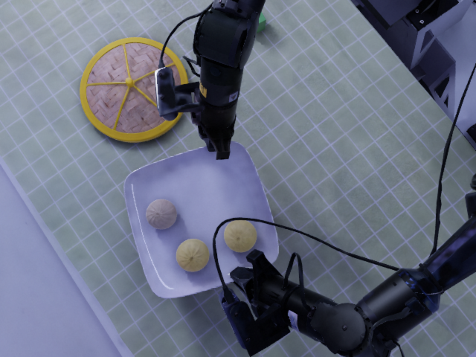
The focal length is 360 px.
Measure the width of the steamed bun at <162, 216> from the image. 2.0 inches
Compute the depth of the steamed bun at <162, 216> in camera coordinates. 23.1 inches
